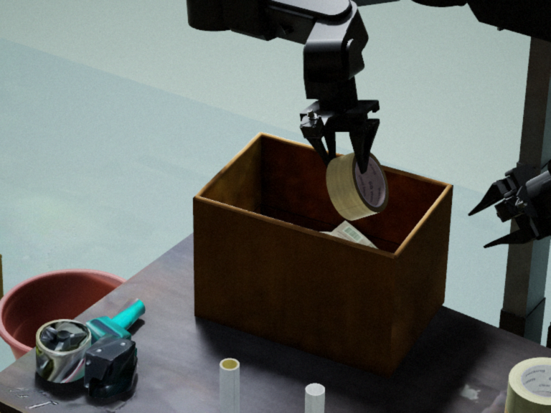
Query: Estimate the camera's range to the beige tape roll @ (346, 193).
a: 2.61m b: 21.63m c: 10.70m d: 5.29m
Result: a
Query: Estimate the camera's range to the surface at (247, 278).
a: 7.09m b: 2.82m c: 4.47m d: 1.77m
Result: b
Query: Estimate the camera's range to the surface at (125, 309).
a: 2.86m b: 6.78m c: 4.41m d: 1.86m
Result: a
Query: Estimate the camera's range to the brown box @ (363, 293).
a: 4.77m b: 2.72m c: 1.55m d: 0.88m
Result: b
Query: Estimate the camera's range to the grey tube @ (231, 395).
a: 4.89m b: 2.63m
Result: b
